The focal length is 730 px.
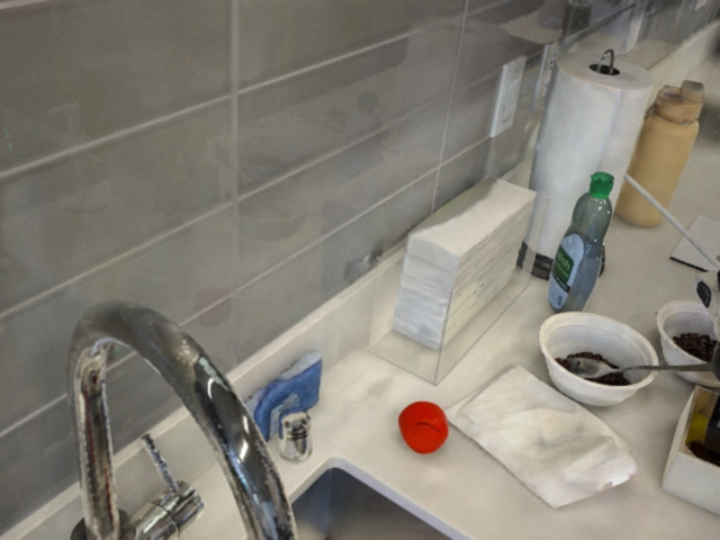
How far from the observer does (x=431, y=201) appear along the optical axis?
1045mm

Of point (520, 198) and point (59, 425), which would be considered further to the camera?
point (520, 198)

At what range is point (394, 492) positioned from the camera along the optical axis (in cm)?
80.9

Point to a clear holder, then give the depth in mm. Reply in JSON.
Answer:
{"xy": [432, 331], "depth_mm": 912}

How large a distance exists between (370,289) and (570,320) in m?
0.29

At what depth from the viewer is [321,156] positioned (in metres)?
0.77

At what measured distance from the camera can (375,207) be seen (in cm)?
91.0

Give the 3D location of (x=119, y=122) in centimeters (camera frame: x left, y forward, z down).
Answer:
(17.4, 53.1, -10.7)

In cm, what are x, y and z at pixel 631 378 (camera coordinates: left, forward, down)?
(-36.2, 97.8, 14.5)

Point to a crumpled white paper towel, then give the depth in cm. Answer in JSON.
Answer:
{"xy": [519, 403], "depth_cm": 92.6}

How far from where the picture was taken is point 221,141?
62.9 centimetres

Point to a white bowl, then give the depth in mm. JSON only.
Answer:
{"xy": [555, 336], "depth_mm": 1009}

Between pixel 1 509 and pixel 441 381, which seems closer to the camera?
pixel 1 509

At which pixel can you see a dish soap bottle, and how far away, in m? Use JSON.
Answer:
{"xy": [583, 266], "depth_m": 1.029}

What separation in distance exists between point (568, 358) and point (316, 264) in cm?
39.7

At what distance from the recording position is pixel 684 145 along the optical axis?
1273 millimetres

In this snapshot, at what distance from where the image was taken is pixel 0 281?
1.644 ft

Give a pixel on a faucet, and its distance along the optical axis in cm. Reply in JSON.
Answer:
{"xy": [251, 496], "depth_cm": 37.0}

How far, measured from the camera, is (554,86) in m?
1.07

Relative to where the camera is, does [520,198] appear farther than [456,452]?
Yes

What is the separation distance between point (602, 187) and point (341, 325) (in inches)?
15.65

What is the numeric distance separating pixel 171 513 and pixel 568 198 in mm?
728
